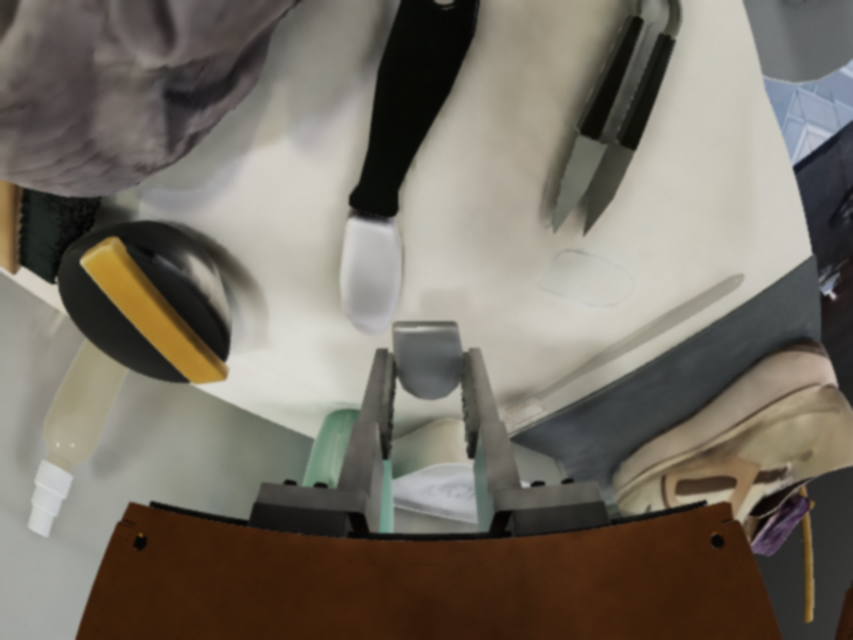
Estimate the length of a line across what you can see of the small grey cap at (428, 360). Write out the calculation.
Physical size ~ 2.5 cm
Opposite edges: (394, 360), (462, 360)
Size in the image = 462 - 394 = 68 px
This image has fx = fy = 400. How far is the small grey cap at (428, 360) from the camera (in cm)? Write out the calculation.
Depth = focal length * physical size / size in the image = 400 * 2.5 / 68 = 14.7 cm
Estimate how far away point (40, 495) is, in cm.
12.3
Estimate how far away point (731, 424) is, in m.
0.245
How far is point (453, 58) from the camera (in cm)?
10.6
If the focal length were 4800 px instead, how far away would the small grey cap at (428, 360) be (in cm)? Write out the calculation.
Depth = focal length * physical size / size in the image = 4800 * 2.5 / 68 = 176.5 cm
